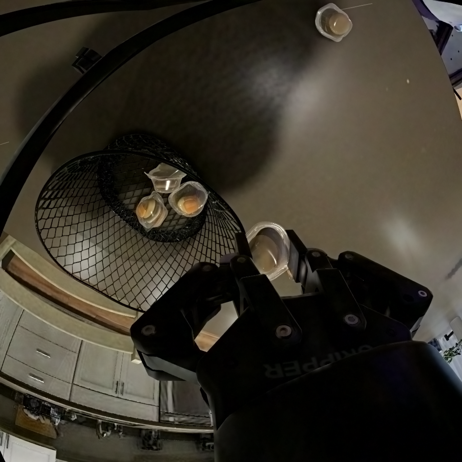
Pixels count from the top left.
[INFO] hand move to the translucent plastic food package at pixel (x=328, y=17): right 6.8 centimetres, up 19.9 centimetres and forward 4.4 centimetres
